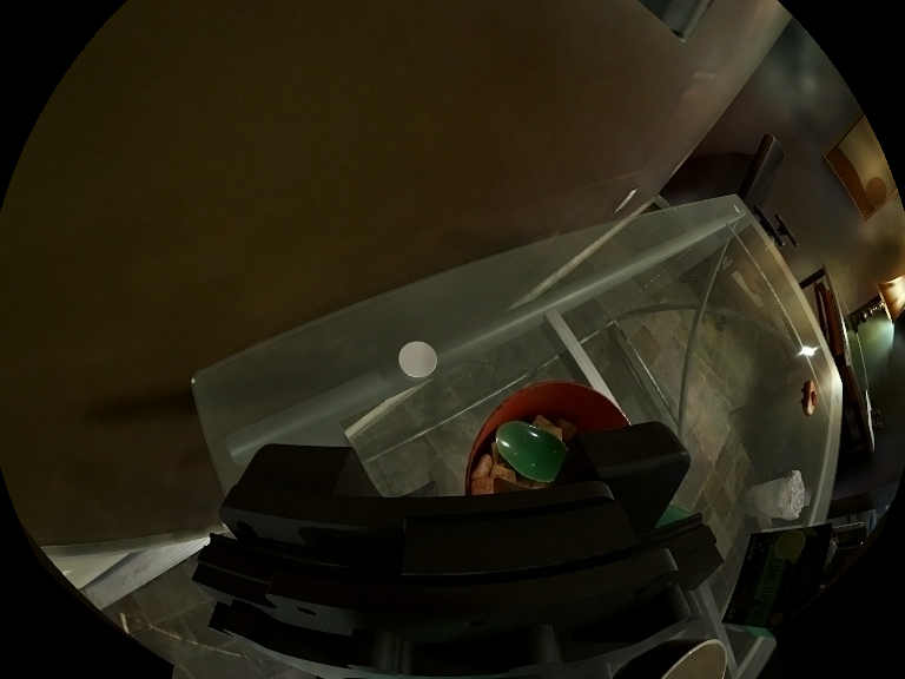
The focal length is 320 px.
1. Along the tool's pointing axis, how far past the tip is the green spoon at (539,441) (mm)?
around 42 mm
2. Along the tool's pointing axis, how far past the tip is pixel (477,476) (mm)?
around 23 mm
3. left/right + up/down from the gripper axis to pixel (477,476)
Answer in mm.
right: 9 mm / down: 19 mm
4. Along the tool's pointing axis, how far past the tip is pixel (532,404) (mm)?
around 55 mm
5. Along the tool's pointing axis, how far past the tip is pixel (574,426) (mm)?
around 52 mm
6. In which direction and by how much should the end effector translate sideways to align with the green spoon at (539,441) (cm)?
right: 4.9 cm
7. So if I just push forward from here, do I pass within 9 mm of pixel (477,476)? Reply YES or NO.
NO
